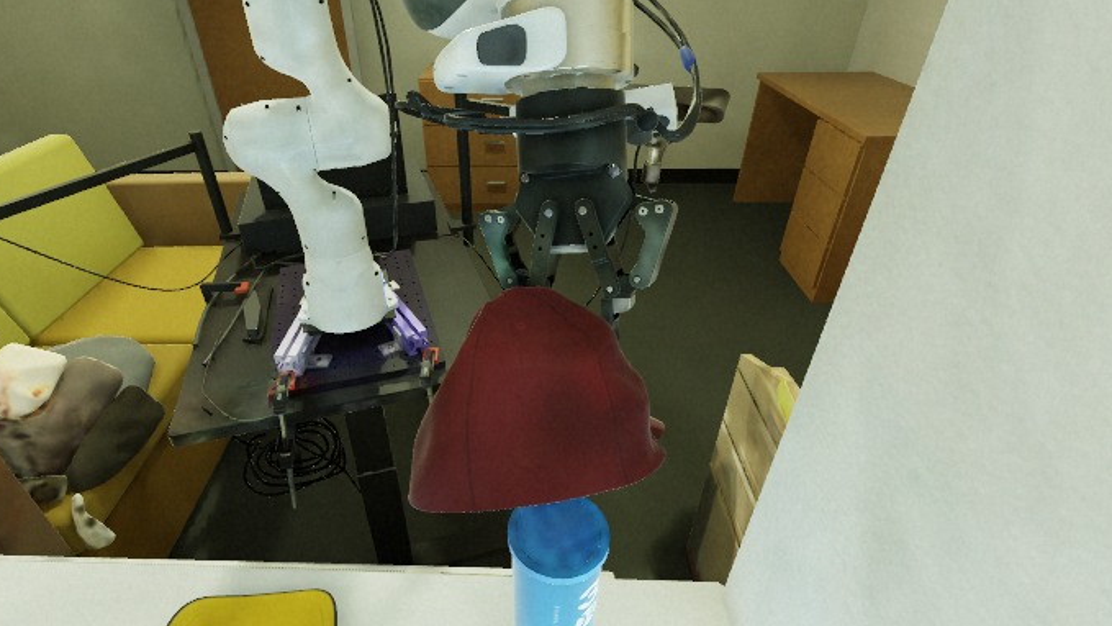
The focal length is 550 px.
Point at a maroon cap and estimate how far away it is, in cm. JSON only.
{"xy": [572, 435], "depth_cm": 30.3}
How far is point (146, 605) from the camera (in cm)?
60.9
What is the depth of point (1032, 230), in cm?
23.7
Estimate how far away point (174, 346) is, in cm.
158.4
